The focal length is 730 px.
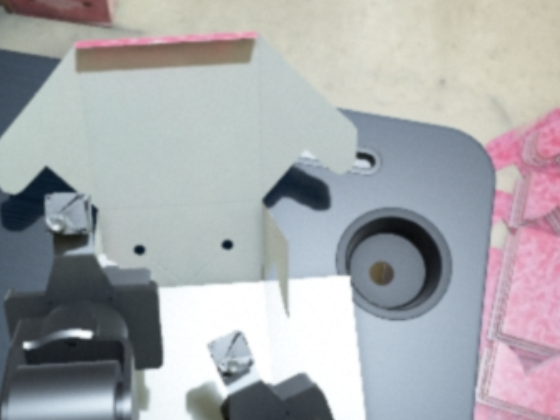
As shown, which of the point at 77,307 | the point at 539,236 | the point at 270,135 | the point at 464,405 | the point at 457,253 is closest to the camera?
the point at 77,307

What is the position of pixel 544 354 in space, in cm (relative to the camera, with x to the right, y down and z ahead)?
(31.6, 17.4, 90.1)

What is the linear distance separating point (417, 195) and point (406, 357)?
0.152m

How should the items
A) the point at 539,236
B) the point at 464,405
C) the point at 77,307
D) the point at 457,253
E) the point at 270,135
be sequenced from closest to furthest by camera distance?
the point at 77,307
the point at 270,135
the point at 464,405
the point at 457,253
the point at 539,236

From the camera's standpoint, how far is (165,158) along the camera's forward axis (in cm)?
59.6

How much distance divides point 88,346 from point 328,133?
0.271 metres

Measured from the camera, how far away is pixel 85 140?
58.2 cm

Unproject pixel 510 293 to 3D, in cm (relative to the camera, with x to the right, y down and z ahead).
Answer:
(27.9, 10.1, 90.8)

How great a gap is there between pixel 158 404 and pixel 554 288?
53.4 centimetres

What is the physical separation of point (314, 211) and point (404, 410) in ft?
0.635

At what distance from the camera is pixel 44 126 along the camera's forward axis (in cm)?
57.0

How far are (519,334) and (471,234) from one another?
0.870 feet

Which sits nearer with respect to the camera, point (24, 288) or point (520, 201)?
point (24, 288)

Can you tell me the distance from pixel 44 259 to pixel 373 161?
32.2 centimetres

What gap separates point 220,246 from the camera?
636 millimetres

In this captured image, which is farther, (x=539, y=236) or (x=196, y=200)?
(x=539, y=236)

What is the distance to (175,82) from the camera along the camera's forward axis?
1.873 ft

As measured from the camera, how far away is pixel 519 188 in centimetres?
97.7

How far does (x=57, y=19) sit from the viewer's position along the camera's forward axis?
1.009 m

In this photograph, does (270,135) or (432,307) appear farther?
(432,307)

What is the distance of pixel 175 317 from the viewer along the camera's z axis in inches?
25.18

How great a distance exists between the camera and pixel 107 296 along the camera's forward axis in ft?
1.537

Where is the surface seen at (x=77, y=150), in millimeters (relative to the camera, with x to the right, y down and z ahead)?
(-165, -49, 583)
